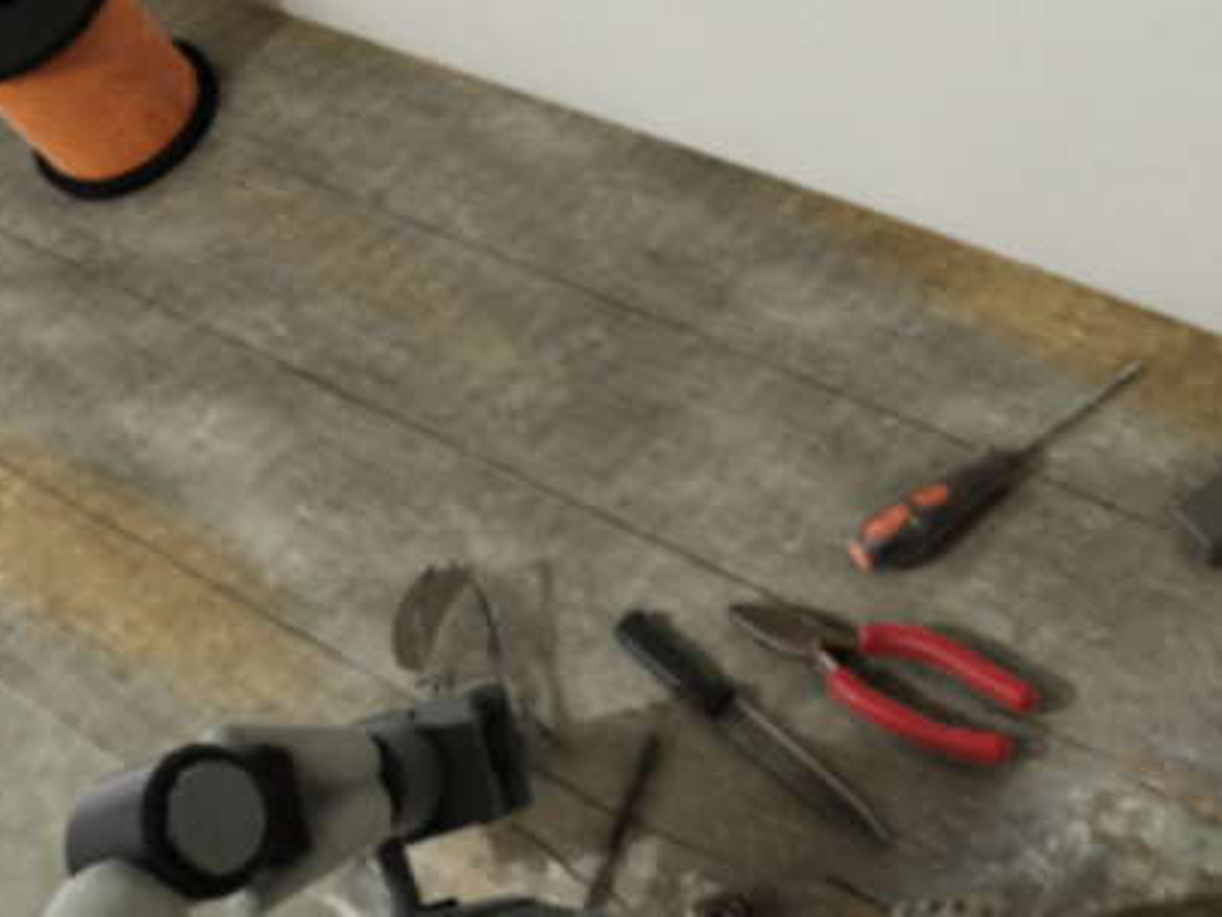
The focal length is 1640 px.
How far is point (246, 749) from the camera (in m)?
0.737
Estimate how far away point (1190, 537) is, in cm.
92.2
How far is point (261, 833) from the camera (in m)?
0.684
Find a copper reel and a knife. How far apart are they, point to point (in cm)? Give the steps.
Copper reel: pixel (37, 40), depth ≈ 117.6 cm
Knife: pixel (745, 721), depth ≈ 93.9 cm
Difference across the image ≈ 68.3 cm
Depth difference = 117.6 - 93.9 = 23.7 cm
Total distance = √(difference across the image² + depth difference²) = √(68.3² + 23.7²) = 72.3 cm
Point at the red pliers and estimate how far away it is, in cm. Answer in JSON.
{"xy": [803, 640], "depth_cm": 94.1}
